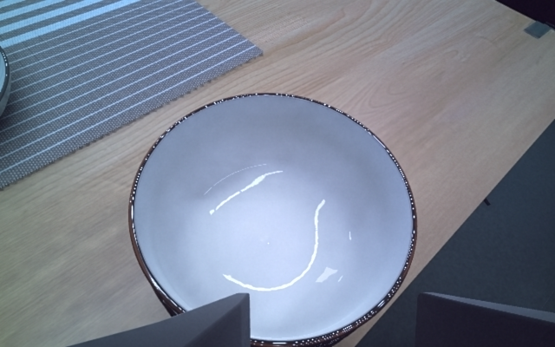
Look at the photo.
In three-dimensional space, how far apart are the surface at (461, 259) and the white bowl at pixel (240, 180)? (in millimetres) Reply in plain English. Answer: Around 979 mm, point to point.
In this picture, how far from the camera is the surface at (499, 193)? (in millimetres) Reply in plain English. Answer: Estimated at 1122 mm.
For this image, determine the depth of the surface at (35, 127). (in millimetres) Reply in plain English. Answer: 276 mm, roughly.
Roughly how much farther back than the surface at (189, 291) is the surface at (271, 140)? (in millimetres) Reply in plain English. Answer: It's 41 mm deeper.
